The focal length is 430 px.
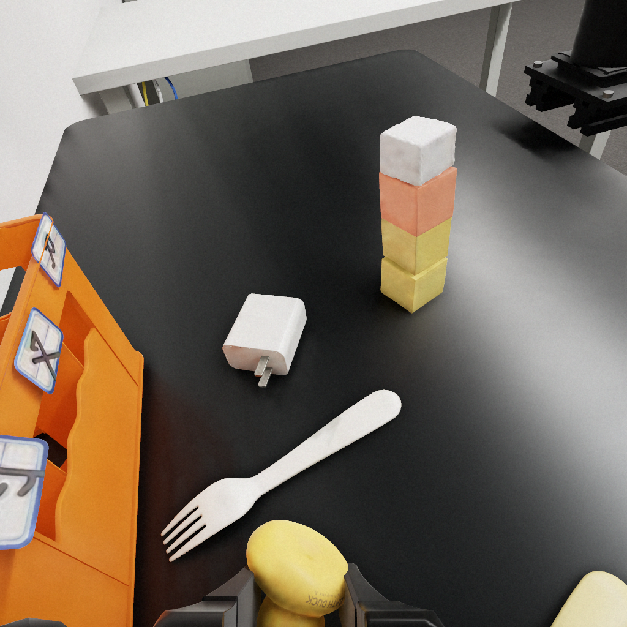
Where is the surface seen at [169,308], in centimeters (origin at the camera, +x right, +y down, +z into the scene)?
(-12.2, -0.4, 36.1)

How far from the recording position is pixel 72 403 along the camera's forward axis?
247 mm

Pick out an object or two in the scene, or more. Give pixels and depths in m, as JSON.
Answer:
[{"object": "yellow block", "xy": [424, 246], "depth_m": 0.290}, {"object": "white charger plug", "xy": [269, 332], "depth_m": 0.290}, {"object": "white block", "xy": [401, 155], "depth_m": 0.252}, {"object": "salmon orange block", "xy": [395, 208], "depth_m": 0.281}, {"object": "white fork", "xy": [219, 514], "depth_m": 0.227}, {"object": "yellow rubber duck", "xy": [311, 572], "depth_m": 0.163}]

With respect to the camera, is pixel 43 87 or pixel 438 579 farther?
pixel 43 87

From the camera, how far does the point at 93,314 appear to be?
0.254 meters

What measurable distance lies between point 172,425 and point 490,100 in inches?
22.21

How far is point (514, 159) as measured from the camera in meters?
0.459

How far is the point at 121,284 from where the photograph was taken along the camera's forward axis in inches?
15.39

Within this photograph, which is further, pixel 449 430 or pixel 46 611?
pixel 449 430

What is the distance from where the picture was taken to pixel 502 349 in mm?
293

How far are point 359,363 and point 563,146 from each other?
0.364 m

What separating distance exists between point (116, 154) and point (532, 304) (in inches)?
21.86

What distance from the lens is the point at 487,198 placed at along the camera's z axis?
1.366 ft

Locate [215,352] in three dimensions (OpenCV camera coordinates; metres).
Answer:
(-0.074, 0.029, 0.321)

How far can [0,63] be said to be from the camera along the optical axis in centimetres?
52.3

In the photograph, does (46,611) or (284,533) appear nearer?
(46,611)

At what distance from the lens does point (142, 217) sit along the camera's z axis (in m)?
0.467

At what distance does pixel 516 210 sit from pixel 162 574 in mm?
395
